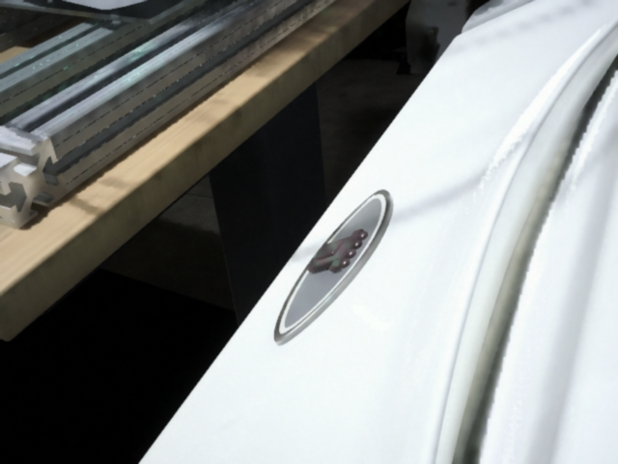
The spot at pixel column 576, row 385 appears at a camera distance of 6 in.
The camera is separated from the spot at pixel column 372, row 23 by 25 in.
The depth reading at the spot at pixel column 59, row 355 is 43 in.
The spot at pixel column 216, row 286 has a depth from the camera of 64 in.
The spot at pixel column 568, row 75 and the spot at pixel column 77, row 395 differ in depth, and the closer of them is the spot at pixel column 568, row 75.
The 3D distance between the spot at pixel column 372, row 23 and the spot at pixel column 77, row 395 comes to 27 in.
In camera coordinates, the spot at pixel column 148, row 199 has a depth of 16 in.
